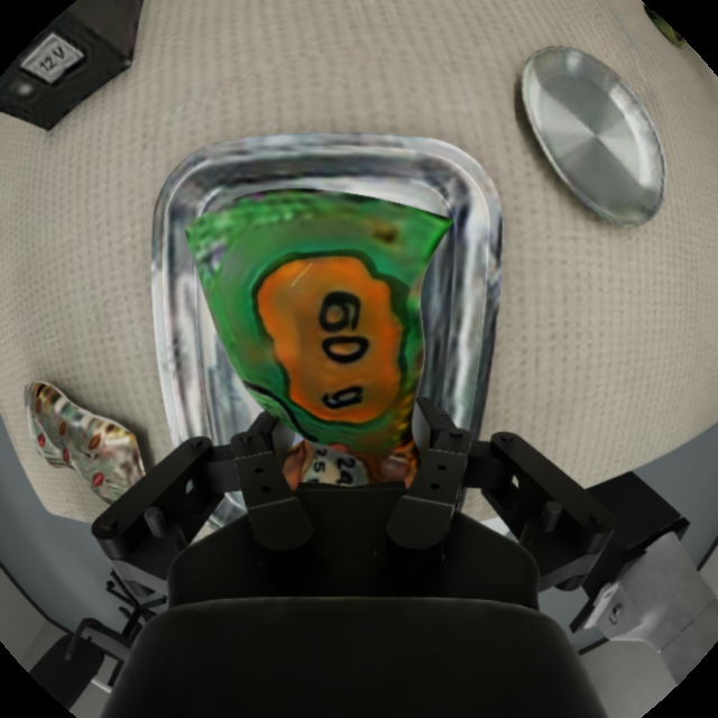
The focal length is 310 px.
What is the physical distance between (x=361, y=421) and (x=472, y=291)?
0.096 metres

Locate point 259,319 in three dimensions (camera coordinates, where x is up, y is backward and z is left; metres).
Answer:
(0.014, -0.105, 0.034)

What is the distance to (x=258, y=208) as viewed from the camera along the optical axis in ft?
0.352

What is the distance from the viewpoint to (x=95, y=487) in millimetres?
174

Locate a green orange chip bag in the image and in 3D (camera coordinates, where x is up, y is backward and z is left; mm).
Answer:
(346, 323), at (12, -103, 4)

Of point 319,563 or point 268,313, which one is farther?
point 268,313

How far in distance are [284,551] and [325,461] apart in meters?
0.080

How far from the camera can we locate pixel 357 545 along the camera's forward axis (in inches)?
2.40

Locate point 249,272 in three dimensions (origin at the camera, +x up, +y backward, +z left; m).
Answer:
(0.030, -0.102, 0.038)

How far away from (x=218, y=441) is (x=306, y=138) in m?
0.193

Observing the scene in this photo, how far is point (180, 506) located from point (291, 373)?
0.197 ft

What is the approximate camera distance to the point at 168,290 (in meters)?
0.154

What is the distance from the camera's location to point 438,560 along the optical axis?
0.054 m

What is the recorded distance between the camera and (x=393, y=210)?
0.111 m

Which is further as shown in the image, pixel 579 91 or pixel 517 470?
pixel 579 91

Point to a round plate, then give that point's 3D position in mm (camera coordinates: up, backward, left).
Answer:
(592, 155), at (143, -144, -164)

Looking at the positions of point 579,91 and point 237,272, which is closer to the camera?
point 237,272

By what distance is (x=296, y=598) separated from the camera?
0.085 ft

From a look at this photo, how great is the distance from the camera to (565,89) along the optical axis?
131 millimetres
